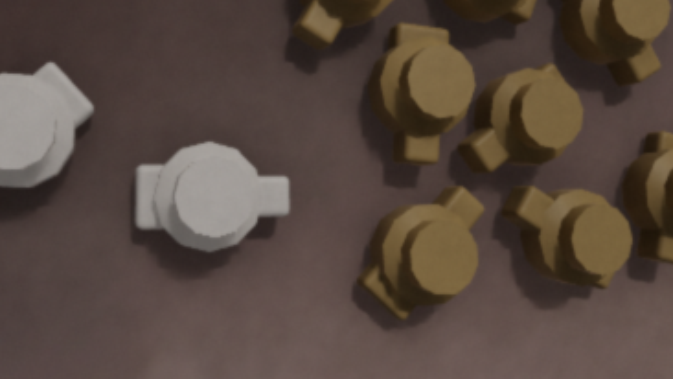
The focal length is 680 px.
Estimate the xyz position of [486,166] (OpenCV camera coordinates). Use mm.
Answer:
(25, -4, 120)

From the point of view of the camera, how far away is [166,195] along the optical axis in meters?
0.100

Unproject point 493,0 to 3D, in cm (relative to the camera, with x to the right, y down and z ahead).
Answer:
(2.7, -3.2, 11.9)

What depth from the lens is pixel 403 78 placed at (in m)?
0.110

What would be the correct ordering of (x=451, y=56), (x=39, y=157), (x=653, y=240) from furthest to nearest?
(x=653, y=240)
(x=451, y=56)
(x=39, y=157)

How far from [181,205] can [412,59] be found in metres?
0.043

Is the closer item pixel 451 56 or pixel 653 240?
pixel 451 56

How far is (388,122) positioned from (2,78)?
6.2 centimetres

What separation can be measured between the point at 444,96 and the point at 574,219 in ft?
0.102

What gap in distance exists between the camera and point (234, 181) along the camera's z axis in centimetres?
9.9

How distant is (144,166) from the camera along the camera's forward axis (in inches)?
4.01

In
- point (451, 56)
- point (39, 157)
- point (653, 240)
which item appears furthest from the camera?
point (653, 240)

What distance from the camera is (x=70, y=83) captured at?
0.322ft

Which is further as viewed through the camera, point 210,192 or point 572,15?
point 572,15

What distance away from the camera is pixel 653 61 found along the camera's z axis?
131 mm

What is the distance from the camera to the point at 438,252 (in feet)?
0.363

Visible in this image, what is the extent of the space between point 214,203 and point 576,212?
62 millimetres

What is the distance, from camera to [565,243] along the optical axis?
0.396 ft

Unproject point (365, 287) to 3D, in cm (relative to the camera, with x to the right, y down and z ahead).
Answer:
(0.4, 1.6, 11.5)

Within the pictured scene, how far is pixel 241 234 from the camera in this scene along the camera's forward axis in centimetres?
10.4

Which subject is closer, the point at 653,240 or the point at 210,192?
the point at 210,192

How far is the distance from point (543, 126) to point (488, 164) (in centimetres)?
1.1

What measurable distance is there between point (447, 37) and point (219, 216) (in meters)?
0.052
